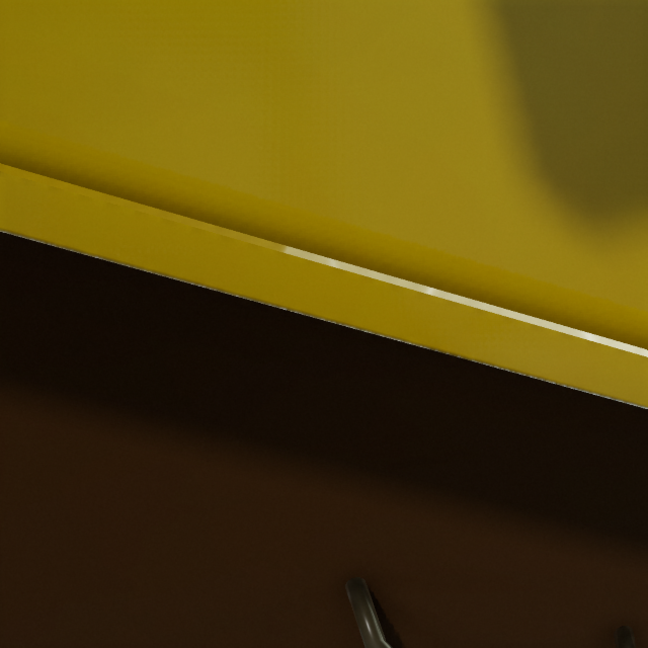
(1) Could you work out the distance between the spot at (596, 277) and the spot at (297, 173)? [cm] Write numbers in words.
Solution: five centimetres
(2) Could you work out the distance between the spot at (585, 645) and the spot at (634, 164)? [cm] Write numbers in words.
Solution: twenty-three centimetres
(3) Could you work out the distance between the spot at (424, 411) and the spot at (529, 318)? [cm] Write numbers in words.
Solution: thirteen centimetres
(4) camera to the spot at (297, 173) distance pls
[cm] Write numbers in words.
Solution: twenty centimetres
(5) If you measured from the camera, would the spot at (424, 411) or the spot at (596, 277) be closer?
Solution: the spot at (596, 277)
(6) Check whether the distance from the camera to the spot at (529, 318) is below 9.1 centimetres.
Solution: no
